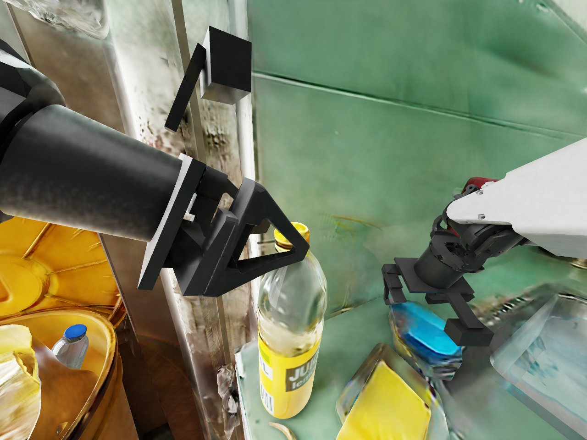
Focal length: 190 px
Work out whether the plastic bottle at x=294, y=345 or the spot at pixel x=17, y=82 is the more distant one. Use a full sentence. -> Of the plastic bottle at x=294, y=345 and the spot at pixel x=17, y=82, the more remote from the camera is the plastic bottle at x=294, y=345.
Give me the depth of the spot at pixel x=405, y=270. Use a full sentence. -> The estimated depth of the spot at pixel x=405, y=270 from the camera is 12.8 in.
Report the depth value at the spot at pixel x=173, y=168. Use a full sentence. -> From where the picture was taken, the spot at pixel x=173, y=168 is about 4.2 in away.
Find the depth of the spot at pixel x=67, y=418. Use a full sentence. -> From the lens, the spot at pixel x=67, y=418 is about 11.0 in away.
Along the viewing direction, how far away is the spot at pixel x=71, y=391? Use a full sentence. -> The distance between the lens and the spot at pixel x=71, y=391 is 12.4 in.
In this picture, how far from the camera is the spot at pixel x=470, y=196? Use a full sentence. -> The spot at pixel x=470, y=196 has a depth from the camera of 8.7 in.
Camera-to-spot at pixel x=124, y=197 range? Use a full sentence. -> In this image, the depth of the spot at pixel x=124, y=197 is roughly 3.6 in.
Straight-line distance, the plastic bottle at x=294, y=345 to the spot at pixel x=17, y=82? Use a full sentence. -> A straight line from the plastic bottle at x=294, y=345 to the spot at pixel x=17, y=82 would be 9.5 in long.
